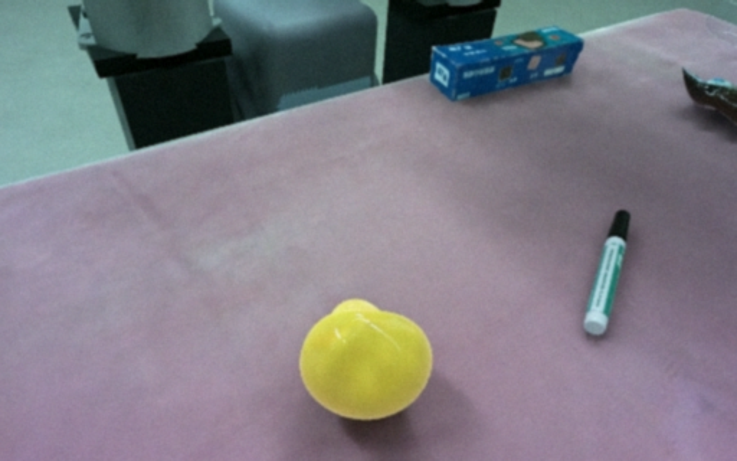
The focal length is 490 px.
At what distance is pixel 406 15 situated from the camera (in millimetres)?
873

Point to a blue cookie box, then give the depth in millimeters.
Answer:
(490,61), 593 millimeters

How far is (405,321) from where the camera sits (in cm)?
27.3

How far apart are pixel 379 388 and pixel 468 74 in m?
0.44

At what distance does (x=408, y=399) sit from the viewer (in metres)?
0.27

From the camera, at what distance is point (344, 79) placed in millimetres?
794

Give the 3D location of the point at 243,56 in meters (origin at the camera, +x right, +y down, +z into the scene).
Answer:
(-0.191, -0.266, 0.753)

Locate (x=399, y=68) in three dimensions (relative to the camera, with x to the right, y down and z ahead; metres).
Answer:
(0.060, -0.312, 0.944)

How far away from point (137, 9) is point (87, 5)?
6.2 cm

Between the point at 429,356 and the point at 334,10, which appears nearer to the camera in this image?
the point at 429,356

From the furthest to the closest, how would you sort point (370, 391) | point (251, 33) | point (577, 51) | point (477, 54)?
1. point (251, 33)
2. point (577, 51)
3. point (477, 54)
4. point (370, 391)

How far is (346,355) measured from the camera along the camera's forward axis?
0.842 ft

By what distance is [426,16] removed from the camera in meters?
0.81

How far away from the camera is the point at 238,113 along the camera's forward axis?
0.78 meters

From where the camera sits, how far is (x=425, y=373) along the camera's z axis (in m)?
0.27

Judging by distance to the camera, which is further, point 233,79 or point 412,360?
point 233,79

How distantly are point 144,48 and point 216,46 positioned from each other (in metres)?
0.09

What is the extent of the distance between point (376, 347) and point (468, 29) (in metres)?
0.75

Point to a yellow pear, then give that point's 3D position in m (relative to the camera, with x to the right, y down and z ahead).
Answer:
(359, 362), at (-0.005, 0.070, 0.259)
